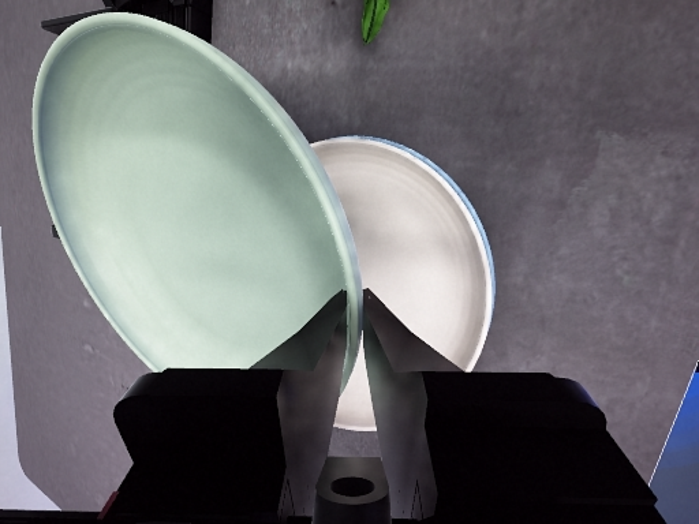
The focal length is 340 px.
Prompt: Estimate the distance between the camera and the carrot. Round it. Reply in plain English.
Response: About 21 centimeters.

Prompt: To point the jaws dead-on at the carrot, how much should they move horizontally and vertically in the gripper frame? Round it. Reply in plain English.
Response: 1 centimeter right and 12 centimeters up, then it's aligned.

